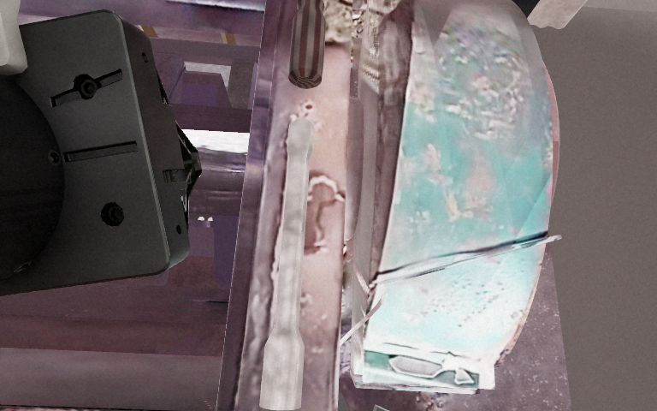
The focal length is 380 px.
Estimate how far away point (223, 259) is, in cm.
59.0
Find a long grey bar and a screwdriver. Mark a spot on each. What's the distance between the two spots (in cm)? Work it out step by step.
Long grey bar: pixel (287, 355), depth ≈ 17.1 cm
Screwdriver: pixel (309, 30), depth ≈ 22.3 cm
Difference in the image plane ≈ 17.2 cm
Depth difference = 22.3 - 17.1 = 5.2 cm
Distance = √(difference in the image plane² + depth difference²) = √(17.2² + 5.2²) = 18.0 cm
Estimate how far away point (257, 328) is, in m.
0.192
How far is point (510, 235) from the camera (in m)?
0.325
